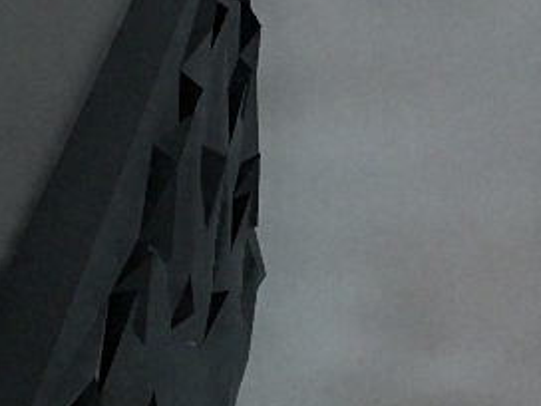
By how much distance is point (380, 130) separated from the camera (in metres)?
0.12

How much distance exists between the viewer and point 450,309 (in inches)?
4.85

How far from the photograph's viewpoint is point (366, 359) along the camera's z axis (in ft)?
0.41

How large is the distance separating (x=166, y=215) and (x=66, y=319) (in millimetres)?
11

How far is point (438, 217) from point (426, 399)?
0.01 m

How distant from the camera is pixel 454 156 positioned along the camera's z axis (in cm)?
11.8

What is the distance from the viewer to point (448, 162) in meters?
0.12

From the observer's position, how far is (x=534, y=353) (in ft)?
0.41

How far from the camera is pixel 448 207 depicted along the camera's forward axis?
120mm

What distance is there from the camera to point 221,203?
0.07 metres

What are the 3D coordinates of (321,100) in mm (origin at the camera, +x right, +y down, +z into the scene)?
(3, -7, 117)

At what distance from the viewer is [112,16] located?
0.06 m

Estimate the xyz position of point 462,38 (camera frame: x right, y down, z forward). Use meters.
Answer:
(0.012, -0.010, 0.115)

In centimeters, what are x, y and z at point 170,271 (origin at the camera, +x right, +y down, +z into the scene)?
(-0.3, 0.2, 6.2)
